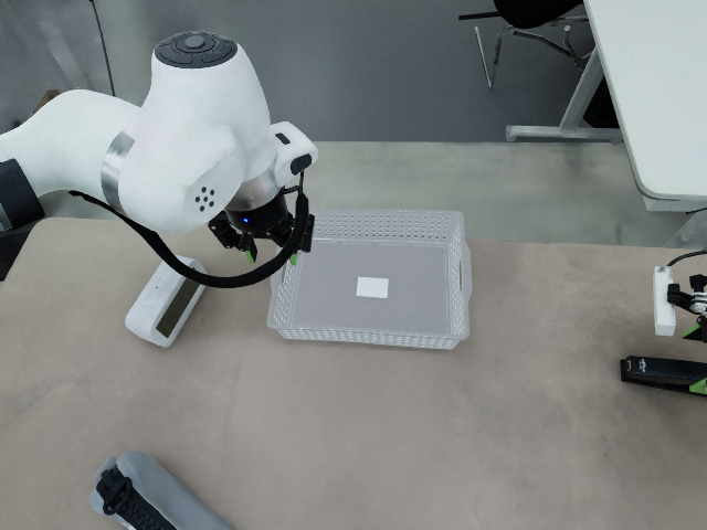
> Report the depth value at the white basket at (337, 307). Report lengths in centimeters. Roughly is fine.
73 cm
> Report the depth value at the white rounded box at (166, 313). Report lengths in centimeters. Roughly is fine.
68 cm
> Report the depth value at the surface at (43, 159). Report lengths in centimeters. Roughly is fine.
39 cm
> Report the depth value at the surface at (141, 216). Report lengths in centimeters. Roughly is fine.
38 cm
